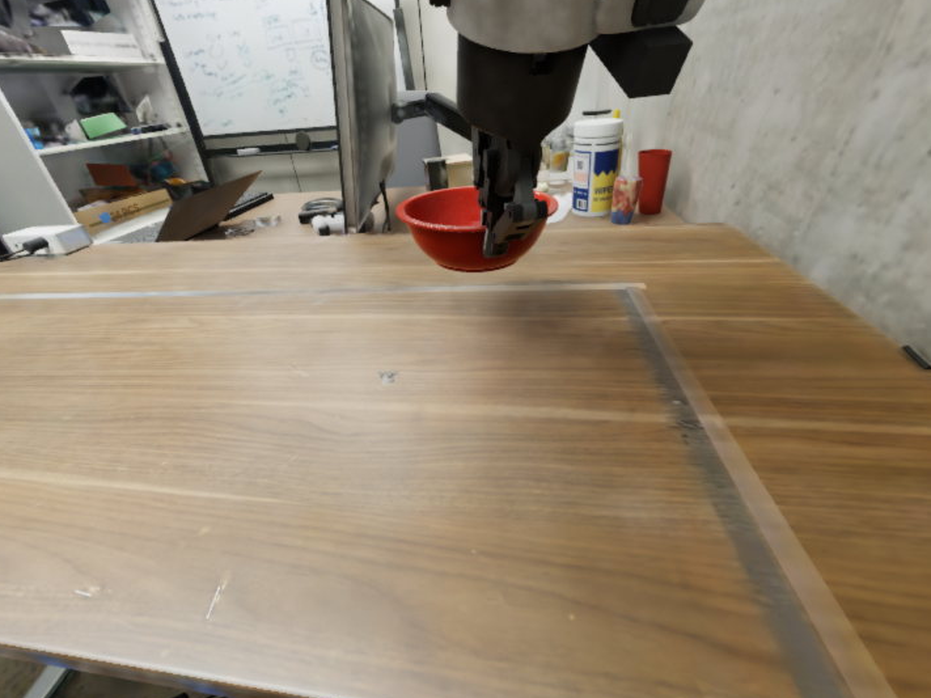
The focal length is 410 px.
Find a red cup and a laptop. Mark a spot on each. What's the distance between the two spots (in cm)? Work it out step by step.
Red cup: at (652, 173), depth ≈ 90.2 cm
Laptop: at (206, 214), depth ≈ 106.9 cm
Difference across the image ≈ 109.2 cm
Depth difference = 106.9 - 90.2 = 16.7 cm
Distance = √(difference across the image² + depth difference²) = √(109.2² + 16.7²) = 110.5 cm
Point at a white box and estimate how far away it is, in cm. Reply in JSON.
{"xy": [73, 241], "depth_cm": 88.6}
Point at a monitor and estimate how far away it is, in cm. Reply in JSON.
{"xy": [360, 109], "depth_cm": 75.5}
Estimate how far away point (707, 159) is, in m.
0.833
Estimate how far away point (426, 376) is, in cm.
41.4
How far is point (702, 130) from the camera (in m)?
0.862
